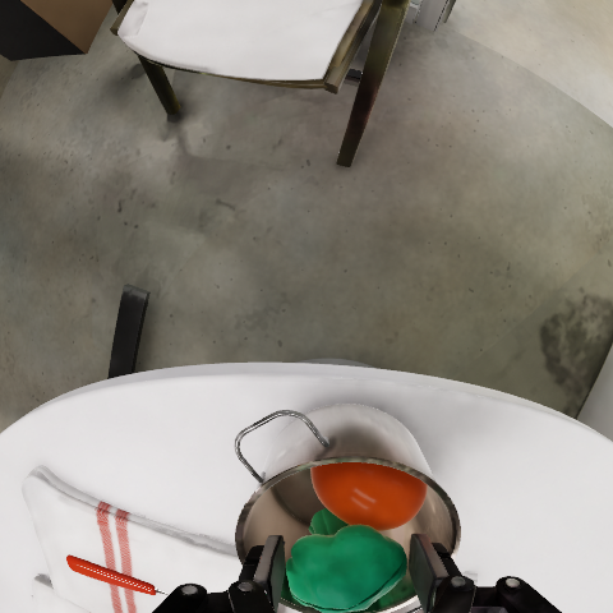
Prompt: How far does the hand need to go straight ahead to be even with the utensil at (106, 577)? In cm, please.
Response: 6 centimeters

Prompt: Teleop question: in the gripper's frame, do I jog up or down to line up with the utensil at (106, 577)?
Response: Down

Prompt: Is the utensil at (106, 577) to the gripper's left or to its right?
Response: Left

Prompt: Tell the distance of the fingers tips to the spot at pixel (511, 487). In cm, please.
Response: 12 centimeters

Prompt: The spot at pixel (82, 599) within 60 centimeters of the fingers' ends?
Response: Yes

